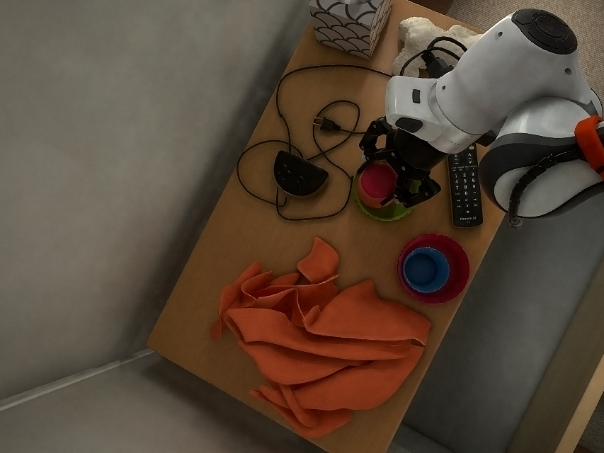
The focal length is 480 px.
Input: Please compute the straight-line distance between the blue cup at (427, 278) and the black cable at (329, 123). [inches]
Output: 13.0 inches
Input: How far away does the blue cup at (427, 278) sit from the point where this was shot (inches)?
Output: 33.2 inches
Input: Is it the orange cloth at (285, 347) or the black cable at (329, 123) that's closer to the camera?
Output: The orange cloth
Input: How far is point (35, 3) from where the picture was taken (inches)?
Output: 16.4 inches
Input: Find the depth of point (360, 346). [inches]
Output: 29.4 inches
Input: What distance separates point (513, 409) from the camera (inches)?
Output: 40.6 inches
